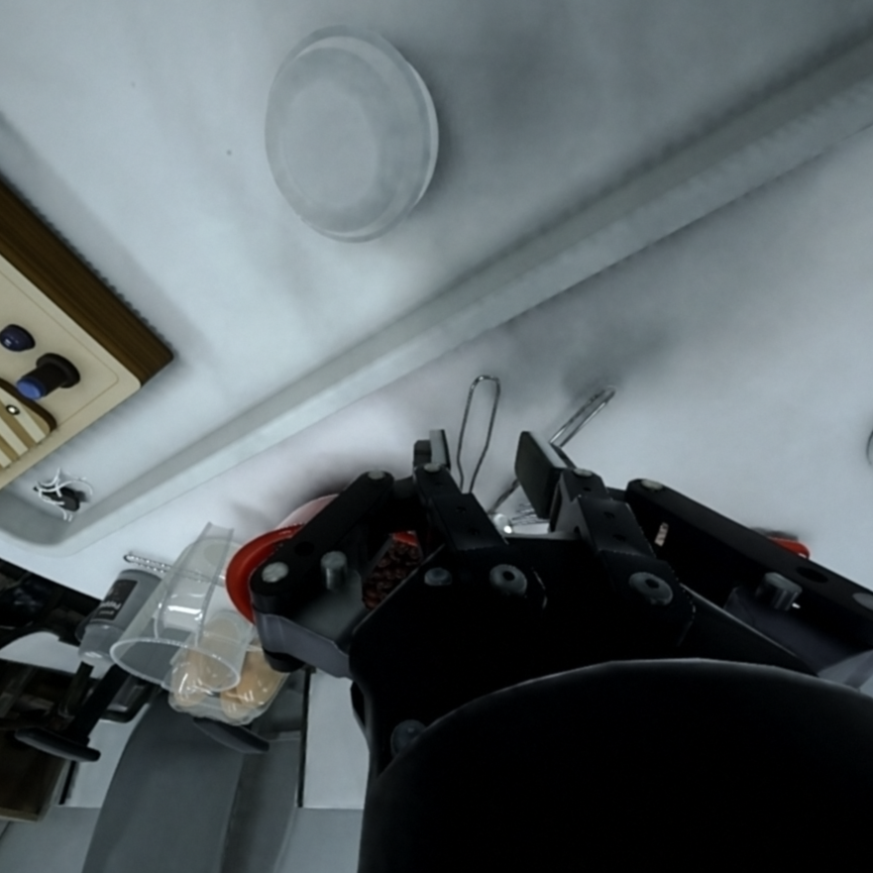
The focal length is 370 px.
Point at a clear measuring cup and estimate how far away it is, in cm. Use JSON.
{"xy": [175, 638], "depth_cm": 22.1}
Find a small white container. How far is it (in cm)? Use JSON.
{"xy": [347, 183], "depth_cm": 7.6}
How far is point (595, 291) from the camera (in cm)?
15.7
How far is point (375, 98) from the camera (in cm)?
6.8
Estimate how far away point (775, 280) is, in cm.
14.9
